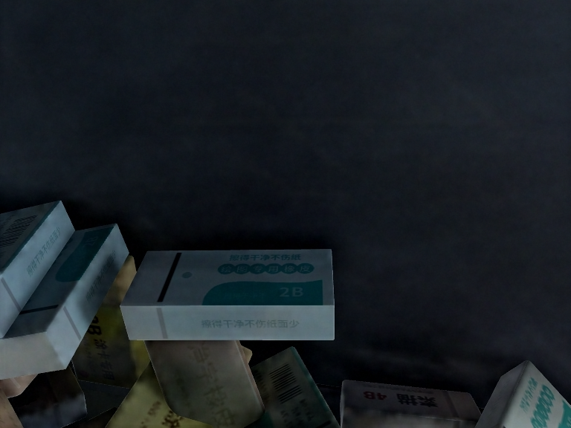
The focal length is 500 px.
> I need to know which of point (411, 185) and point (404, 357) is farther from the camera.
Point (404, 357).
> What's the camera's distance to point (249, 157)? Use m.
0.146 m.
> Tell me how far into the scene point (296, 209) sits, measured from the camera. Use m.
0.151 m.
> Does point (331, 90) lie beyond 0.2 m of the camera?
No.
